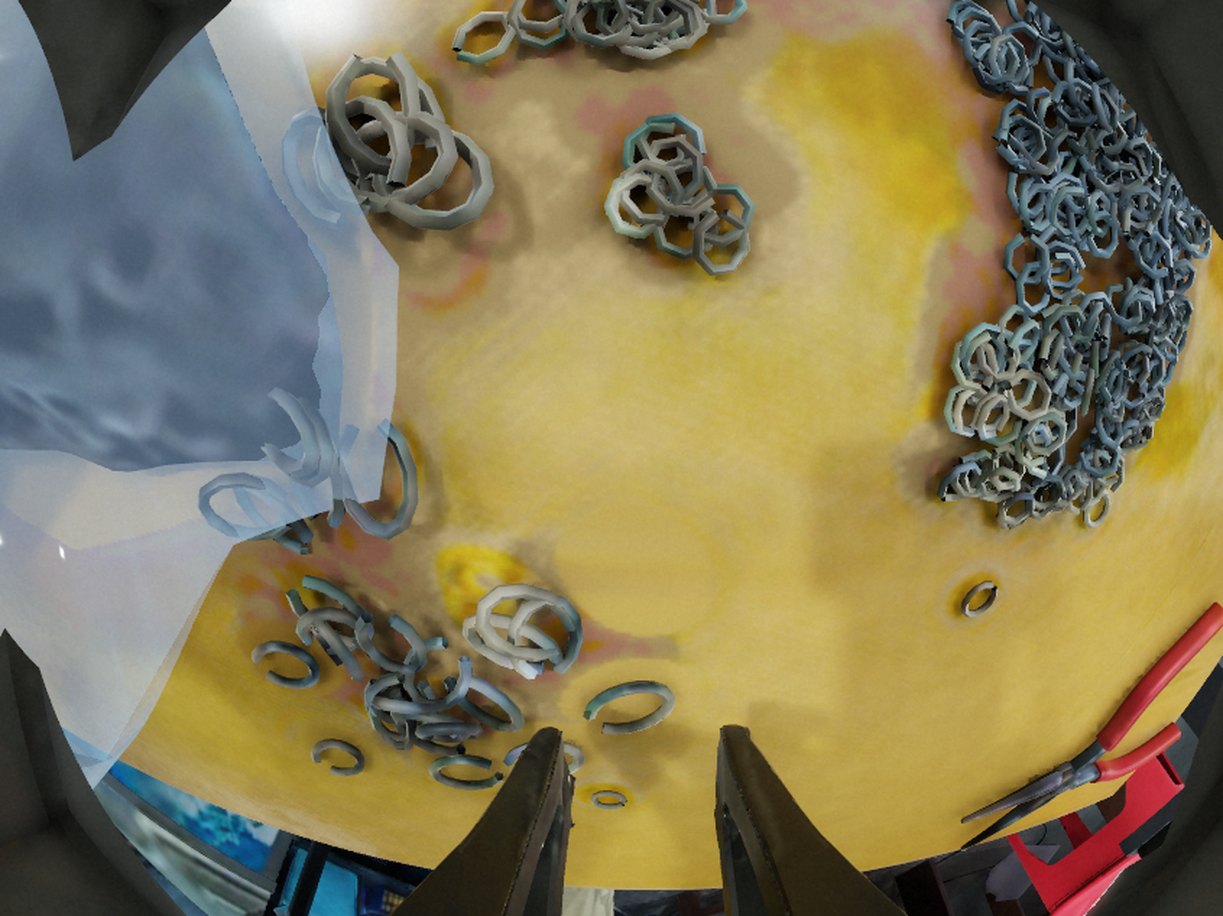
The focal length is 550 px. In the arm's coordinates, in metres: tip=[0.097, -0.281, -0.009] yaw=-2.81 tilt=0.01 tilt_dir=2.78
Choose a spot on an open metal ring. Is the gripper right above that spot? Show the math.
Open metal ring: pixel (616, 727)
Where the gripper would land: (640, 702)
Gap right in the image ≈ -0.004 m
Gap up in the image ≈ -0.005 m
Image right, in the arm's axes = (cos(yaw), sin(yaw)) = (cos(-2.81), sin(-2.81)) = (-0.946, -0.326)
Image up, in the arm's axes = (-sin(yaw), cos(yaw)) = (0.326, -0.946)
Move = gap right × image right + gap up × image up = -0.004 × (-0.946, -0.326) + (-0.005) × (0.326, -0.946) = (0.002, 0.006) m
Target = tip + move = (0.097, -0.281) + (0.002, 0.006) = (0.099, -0.275) m
Distance to move = √(0.002² + 0.006²) = 0.006 m
Lined up (within 0.02 m)? 0.006 < 0.02, so yes
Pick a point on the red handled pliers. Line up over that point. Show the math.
Red handled pliers: pixel (1119, 724)
Where the gripper would land: (640, 702)
Gap right in the image ≈ 0.163 m
Gap up in the image ≈ -0.042 m
Image right, in the arm's axes = (cos(yaw), sin(yaw)) = (cos(-2.81), sin(-2.81)) = (-0.946, -0.326)
Image up, in the arm's axes = (-sin(yaw), cos(yaw)) = (0.326, -0.946)
Move = gap right × image right + gap up × image up = 0.163 × (-0.946, -0.326) + (-0.042) × (0.326, -0.946) = (-0.168, -0.013) m
Target = tip + move = (0.097, -0.281) + (-0.168, -0.013) = (-0.071, -0.294) m
Distance to move = √((-0.168)² + (-0.013)²) = 0.169 m
Lined up before moving (within 0.02 m)? 0.169 ≥ 0.02, so no
